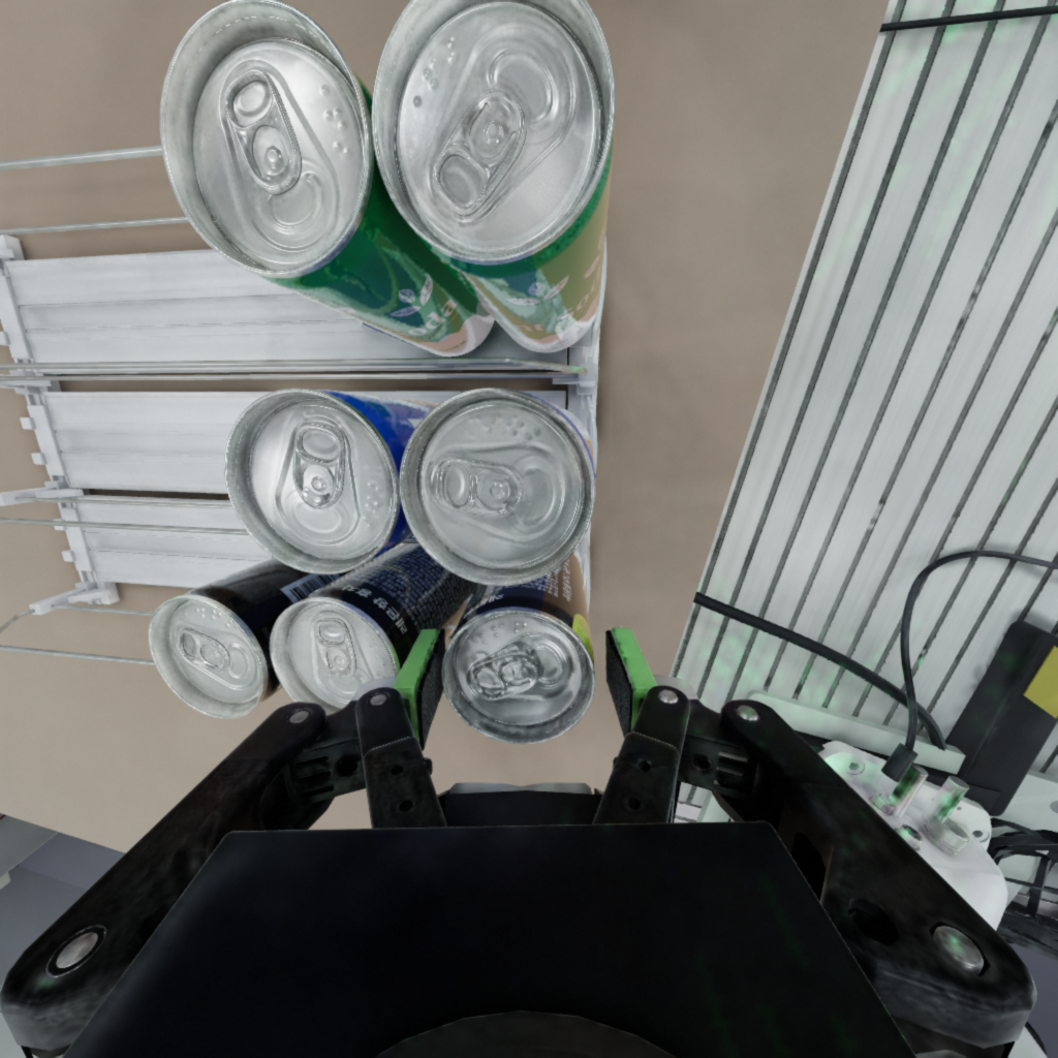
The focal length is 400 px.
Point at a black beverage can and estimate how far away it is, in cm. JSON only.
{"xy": [533, 627], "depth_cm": 13.4}
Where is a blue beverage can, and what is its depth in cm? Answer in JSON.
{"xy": [345, 483], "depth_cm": 11.5}
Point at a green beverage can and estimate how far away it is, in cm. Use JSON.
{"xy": [509, 128], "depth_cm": 8.7}
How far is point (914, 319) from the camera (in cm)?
31.4
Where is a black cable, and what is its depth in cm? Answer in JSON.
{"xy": [777, 628], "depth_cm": 34.1}
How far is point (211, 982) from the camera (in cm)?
2.8
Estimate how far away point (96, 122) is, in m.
0.232
